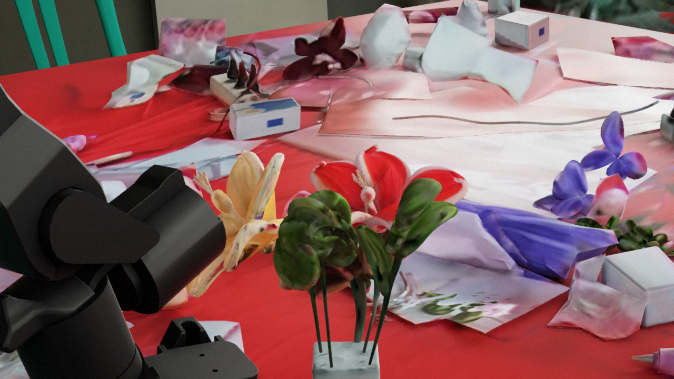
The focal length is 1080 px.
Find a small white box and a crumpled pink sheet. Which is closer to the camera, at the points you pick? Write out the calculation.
Small white box: at (256, 122), depth: about 168.0 cm
Crumpled pink sheet: at (607, 314), depth: about 103.4 cm
Compare the depths: 103.4 < 168.0
Closer: crumpled pink sheet
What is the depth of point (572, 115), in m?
1.72
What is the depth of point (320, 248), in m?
0.71
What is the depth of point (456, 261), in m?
1.18
